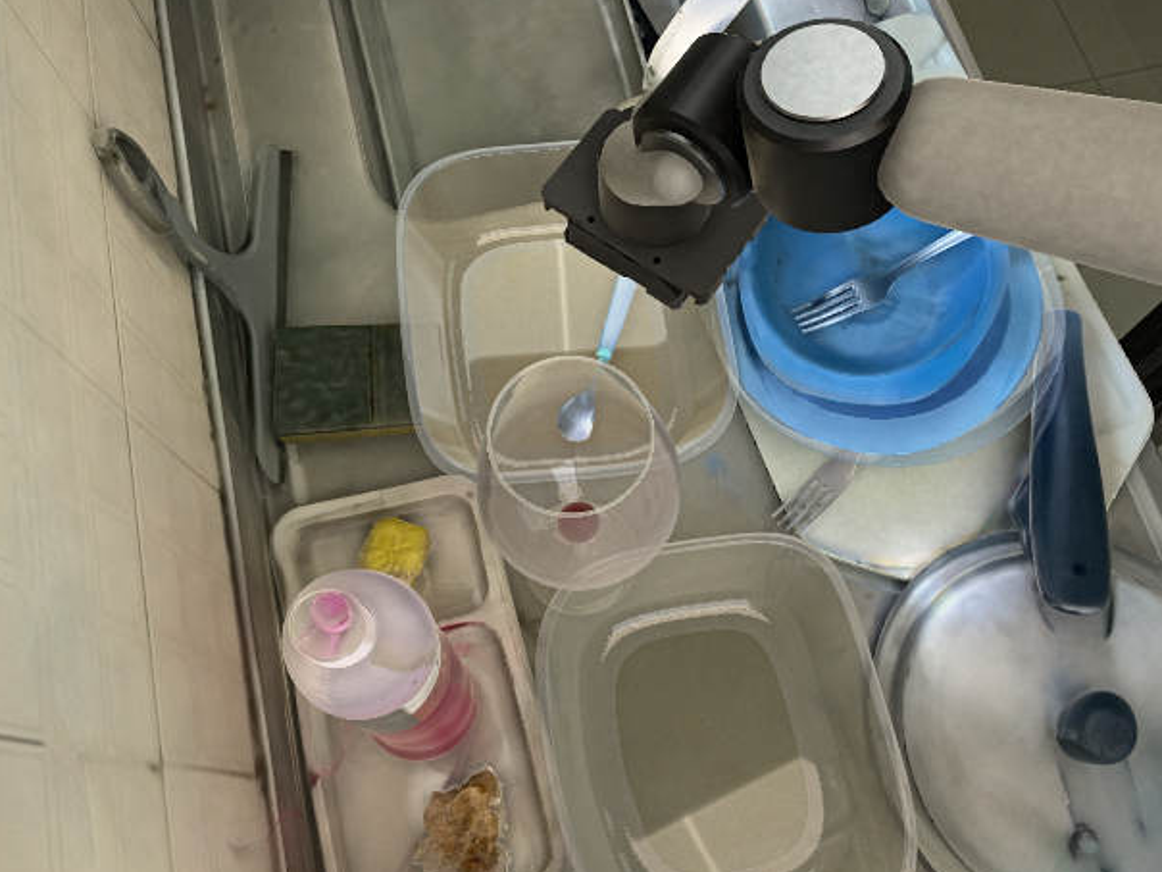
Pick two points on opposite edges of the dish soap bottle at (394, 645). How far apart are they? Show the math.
Physical size ≈ 5.8 cm
Edges: (346, 721), (423, 600)
Size in pixels = sqrt((423 - 346)^2 + (721 - 600)^2) = 143 px
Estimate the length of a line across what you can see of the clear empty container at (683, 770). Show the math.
Physical size ≈ 18.8 cm
Edges: (552, 804), (886, 708)
Size in pixels = sqrt((886 - 552)^2 + (804 - 708)^2) = 348 px
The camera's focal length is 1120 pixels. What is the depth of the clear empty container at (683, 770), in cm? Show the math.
Depth = focal length * physical size / size in pixels = 1120 * 18.8 / 348 = 60.5 cm
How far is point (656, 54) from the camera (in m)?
0.768
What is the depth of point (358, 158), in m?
0.815
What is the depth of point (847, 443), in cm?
68.3
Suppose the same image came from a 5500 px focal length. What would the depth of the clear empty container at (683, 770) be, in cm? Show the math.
Depth = focal length * physical size / size in pixels = 5500 * 18.8 / 348 = 297.1 cm
